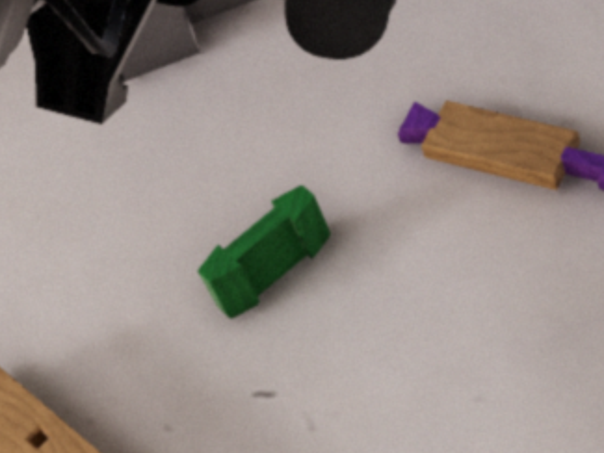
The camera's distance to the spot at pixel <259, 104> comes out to 0.764 m.
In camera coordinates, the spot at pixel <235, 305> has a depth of 0.697 m.
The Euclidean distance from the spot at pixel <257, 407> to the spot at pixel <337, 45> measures 0.259 m.
